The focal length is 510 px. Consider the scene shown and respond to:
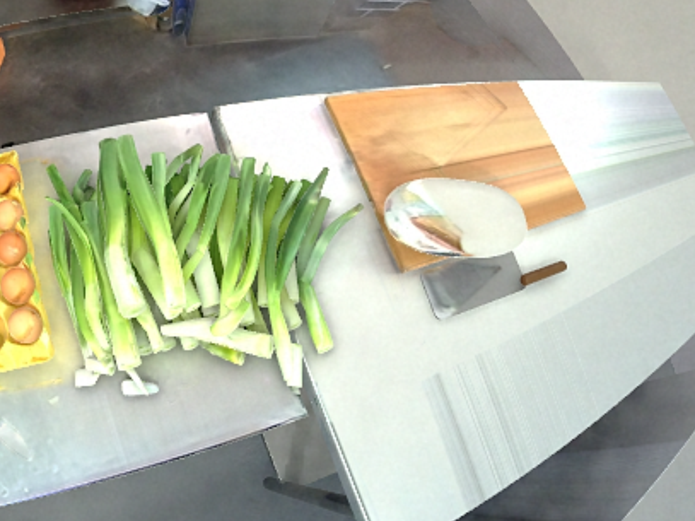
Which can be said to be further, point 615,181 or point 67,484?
point 615,181

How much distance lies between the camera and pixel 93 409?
56.2cm

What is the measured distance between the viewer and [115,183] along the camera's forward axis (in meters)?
0.57

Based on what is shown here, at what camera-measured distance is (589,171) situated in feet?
3.65

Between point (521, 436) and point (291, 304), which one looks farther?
point (521, 436)

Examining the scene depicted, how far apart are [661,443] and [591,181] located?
667mm

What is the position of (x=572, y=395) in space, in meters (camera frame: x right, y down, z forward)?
(0.423, 0.250, 0.861)

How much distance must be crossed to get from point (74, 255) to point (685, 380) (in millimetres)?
1647

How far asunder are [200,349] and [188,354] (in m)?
0.02

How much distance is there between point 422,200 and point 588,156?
25.12 inches

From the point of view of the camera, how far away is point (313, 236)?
29.61 inches

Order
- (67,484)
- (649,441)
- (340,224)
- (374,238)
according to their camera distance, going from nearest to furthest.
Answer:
(67,484) < (340,224) < (374,238) < (649,441)

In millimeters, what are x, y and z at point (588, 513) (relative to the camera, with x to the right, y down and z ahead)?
(531, 544, 922)

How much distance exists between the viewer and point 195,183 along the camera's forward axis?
0.62m

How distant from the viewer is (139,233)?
59.4cm

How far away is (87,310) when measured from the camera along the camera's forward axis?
53.8 cm

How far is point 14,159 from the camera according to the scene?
55.9 centimetres
